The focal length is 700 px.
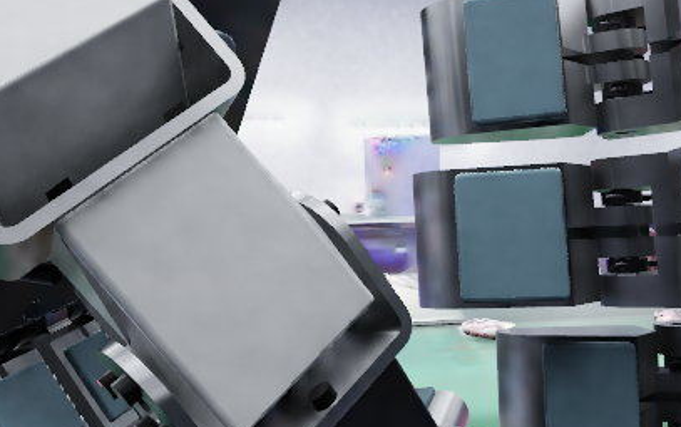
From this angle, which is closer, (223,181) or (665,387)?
(223,181)

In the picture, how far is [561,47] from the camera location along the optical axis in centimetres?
11.7

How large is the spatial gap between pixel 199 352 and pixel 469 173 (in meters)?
0.058

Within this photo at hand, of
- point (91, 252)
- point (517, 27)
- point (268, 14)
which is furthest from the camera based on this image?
point (268, 14)

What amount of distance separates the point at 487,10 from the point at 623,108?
0.096ft

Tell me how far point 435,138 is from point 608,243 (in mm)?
35

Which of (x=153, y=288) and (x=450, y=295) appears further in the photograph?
(x=450, y=295)

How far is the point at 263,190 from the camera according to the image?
9.5 centimetres

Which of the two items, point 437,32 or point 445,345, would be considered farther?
point 445,345

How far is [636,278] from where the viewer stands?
121 mm

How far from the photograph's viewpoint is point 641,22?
0.422 ft

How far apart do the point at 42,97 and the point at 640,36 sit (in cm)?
9.8

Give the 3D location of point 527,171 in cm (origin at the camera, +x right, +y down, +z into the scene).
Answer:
(3.2, -0.7, 11.7)

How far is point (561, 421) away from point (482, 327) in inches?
26.13

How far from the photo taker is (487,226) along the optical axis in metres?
0.118

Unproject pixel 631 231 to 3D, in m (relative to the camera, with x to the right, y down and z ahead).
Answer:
(0.052, 0.003, 0.124)

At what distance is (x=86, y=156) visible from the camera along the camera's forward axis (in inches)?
3.80

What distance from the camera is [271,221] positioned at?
0.311 feet

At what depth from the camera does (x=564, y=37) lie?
117 millimetres

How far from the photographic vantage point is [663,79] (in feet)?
0.383

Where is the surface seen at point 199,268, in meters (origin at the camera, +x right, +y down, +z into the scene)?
(-0.018, 0.007, 0.089)

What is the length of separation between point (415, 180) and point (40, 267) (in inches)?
2.52

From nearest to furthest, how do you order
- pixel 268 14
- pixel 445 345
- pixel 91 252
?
pixel 91 252, pixel 268 14, pixel 445 345
